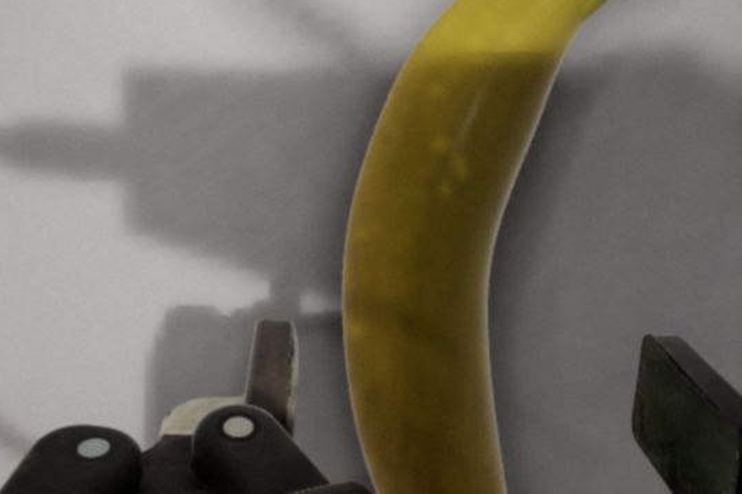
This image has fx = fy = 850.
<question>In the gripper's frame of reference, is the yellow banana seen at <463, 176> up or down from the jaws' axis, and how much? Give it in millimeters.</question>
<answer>up 31</answer>
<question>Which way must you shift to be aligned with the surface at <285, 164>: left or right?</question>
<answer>left</answer>
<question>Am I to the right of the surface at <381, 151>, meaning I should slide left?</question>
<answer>Yes.</answer>
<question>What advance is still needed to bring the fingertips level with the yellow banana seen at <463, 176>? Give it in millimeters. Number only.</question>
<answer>23</answer>
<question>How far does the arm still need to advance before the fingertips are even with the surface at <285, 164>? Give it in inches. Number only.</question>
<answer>2.4</answer>
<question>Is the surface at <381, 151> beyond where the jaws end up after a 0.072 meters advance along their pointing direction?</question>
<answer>No.</answer>
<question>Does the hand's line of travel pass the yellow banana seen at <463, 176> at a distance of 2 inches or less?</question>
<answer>Yes.</answer>
